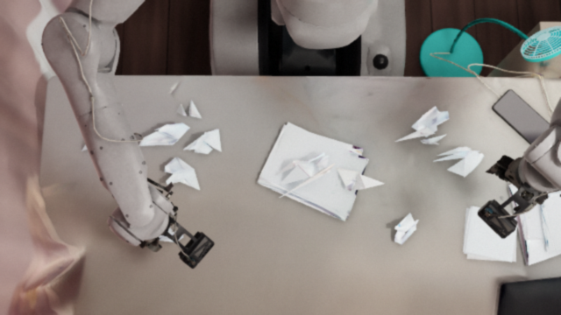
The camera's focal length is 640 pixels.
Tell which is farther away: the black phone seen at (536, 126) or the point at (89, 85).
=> The black phone seen at (536, 126)
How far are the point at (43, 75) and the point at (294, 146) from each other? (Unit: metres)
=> 0.65 meters
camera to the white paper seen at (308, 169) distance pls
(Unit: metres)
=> 1.43 meters
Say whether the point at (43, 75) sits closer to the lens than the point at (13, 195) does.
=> No
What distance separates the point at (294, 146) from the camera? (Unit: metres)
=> 1.49 meters
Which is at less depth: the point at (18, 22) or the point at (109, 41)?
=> The point at (109, 41)
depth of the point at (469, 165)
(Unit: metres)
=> 1.46 meters
